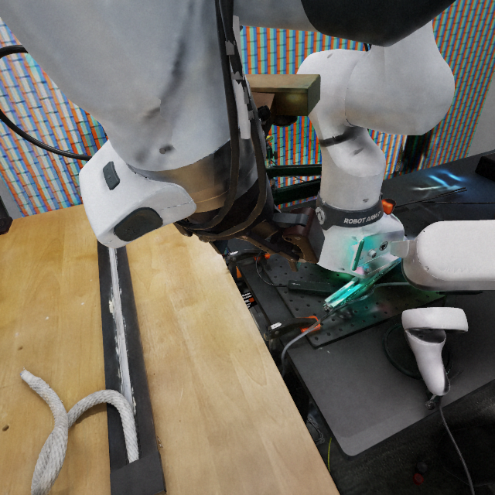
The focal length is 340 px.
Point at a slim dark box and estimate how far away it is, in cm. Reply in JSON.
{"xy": [294, 284], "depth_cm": 71.2}
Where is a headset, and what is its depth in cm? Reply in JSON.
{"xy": [427, 257], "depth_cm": 49.3}
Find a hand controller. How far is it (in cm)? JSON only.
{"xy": [429, 339], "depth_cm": 50.9}
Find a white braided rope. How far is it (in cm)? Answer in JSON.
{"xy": [54, 448], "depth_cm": 45.0}
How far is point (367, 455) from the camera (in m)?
1.14
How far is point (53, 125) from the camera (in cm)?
113.5
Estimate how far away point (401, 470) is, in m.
1.10
